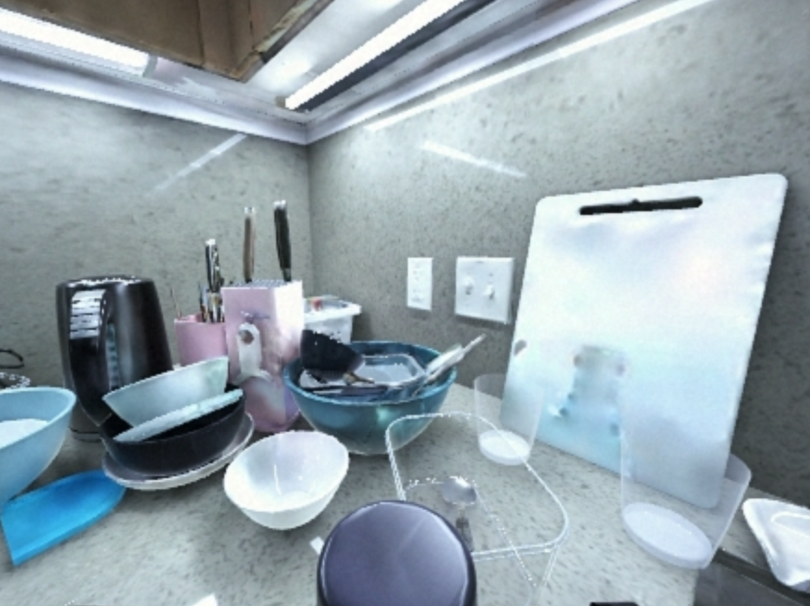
The white bowl at (290, 475) is positioned to the gripper's left.
The arm's lateral step to align the jaws with the point at (119, 555) is 24.7 cm left.
Along where the gripper points, the separation between its tips and the white bowl at (290, 475) is 32.2 cm.
The along-axis distance from the fingertips to the glass at (686, 530) works out to 20.9 cm.
The gripper's remaining advance to be level with the point at (204, 388) is 34.9 cm.
The point at (119, 555) has a depth from the camera of 31.8 cm.
The left/right gap between the gripper fingers and the glass at (686, 530) measures 27.3 cm right.
